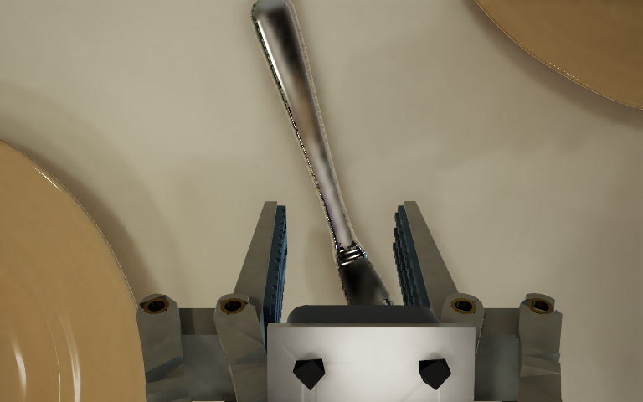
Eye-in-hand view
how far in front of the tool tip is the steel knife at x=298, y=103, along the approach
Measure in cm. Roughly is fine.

6 centimetres.

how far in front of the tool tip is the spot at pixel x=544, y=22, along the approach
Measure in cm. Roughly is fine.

6 centimetres.

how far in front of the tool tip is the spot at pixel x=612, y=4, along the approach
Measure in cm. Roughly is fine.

7 centimetres.

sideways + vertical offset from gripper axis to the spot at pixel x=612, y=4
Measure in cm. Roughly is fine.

It's 11 centimetres to the right and 6 centimetres up.

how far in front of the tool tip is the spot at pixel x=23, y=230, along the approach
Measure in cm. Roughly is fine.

2 centimetres.

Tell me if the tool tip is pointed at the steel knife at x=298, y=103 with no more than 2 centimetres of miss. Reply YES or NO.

NO

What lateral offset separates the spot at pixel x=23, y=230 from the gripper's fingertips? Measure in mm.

Should be 121 millimetres to the left.

